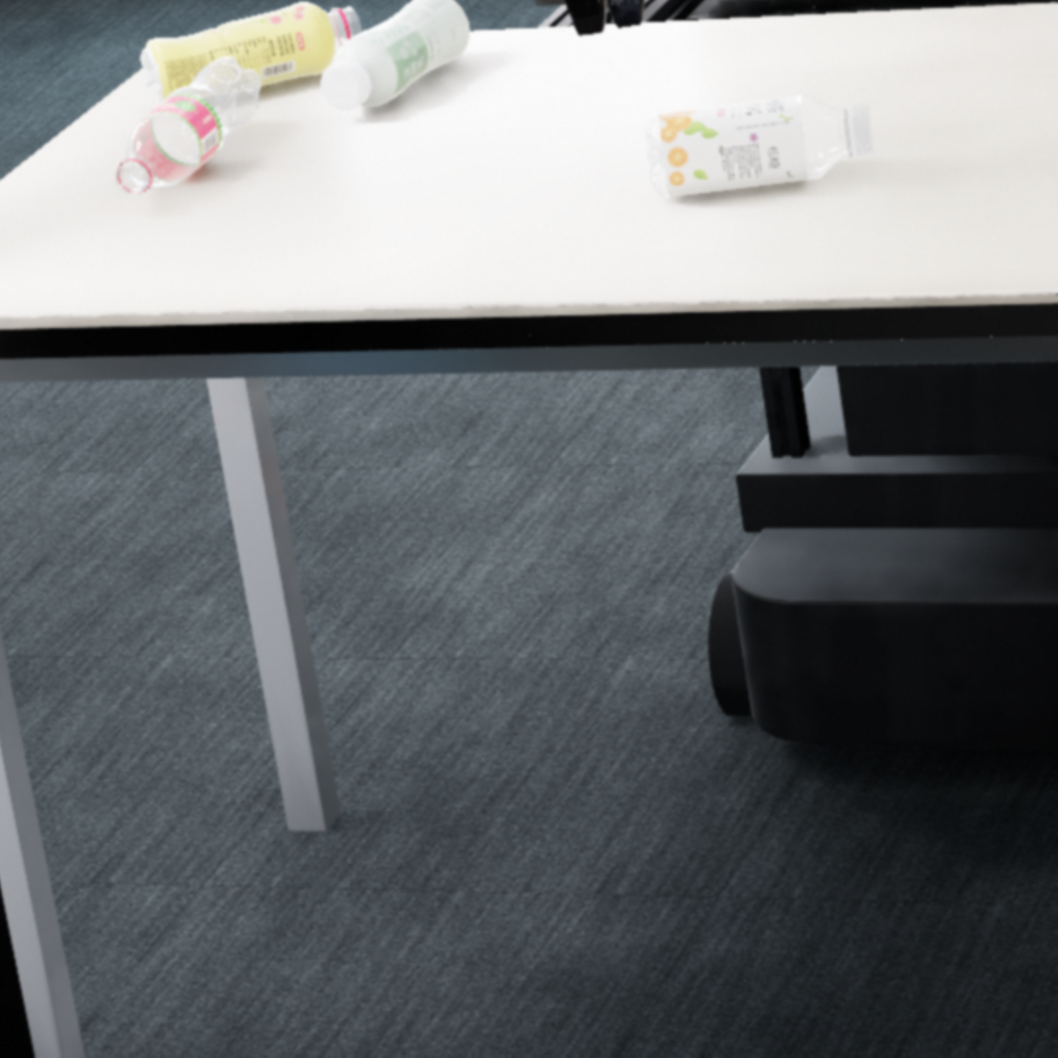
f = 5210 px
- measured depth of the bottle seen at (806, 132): 4.03 metres
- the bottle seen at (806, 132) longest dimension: 0.16 metres
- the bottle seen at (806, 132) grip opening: 0.07 metres
